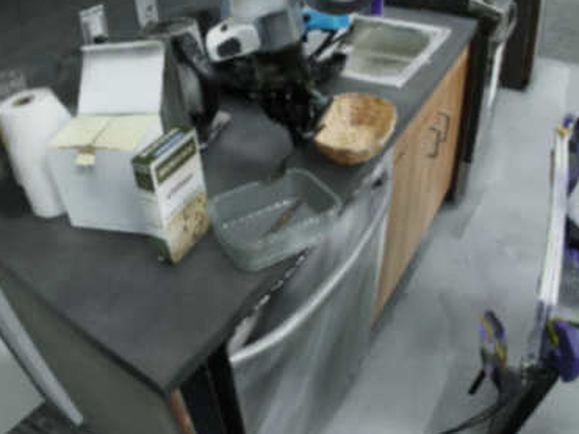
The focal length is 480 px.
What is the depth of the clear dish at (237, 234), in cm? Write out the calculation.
True size ≈ 17.9 cm
Edges: (219, 240), (333, 191)
Apparent size = √((333 - 219)² + (240 - 191)²) = 124 px
Distance = focal length × true size / apparent size = 480 × 17.9 / 124 = 69.3 cm
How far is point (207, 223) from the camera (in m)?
0.726
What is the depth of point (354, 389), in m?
1.324
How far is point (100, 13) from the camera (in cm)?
101.7
